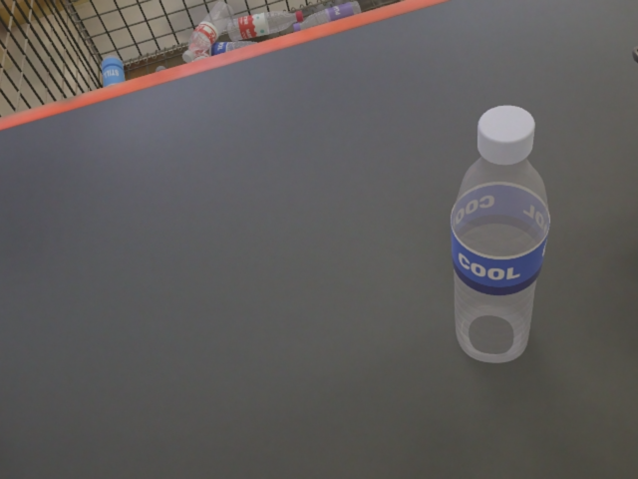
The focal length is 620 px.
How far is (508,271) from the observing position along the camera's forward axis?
394mm

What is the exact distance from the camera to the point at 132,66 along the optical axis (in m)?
1.897

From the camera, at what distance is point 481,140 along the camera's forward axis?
337mm

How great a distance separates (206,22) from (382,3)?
52.7cm

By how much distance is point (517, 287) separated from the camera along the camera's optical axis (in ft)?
1.350

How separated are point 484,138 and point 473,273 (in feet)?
0.359

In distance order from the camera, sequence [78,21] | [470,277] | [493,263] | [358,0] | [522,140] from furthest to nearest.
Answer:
[358,0] > [78,21] > [470,277] > [493,263] > [522,140]

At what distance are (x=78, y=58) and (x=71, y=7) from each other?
0.182 metres

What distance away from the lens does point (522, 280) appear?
0.407m

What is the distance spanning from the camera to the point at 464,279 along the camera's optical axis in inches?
16.74

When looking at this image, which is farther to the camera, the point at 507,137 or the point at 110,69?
the point at 110,69

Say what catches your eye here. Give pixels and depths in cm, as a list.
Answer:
- wire bin (175, 55): 187.8 cm
- clear bottle (498, 221): 36.4 cm

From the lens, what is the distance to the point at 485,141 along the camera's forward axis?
0.334 m

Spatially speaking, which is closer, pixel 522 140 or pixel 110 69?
pixel 522 140

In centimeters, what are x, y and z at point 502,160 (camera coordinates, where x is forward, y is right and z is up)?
(33.7, 10.1, 4.3)

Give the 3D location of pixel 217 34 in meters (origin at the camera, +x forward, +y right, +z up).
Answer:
(1.764, -0.288, 0.584)

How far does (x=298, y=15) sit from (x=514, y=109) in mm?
1590

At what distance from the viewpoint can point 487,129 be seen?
1.098 ft
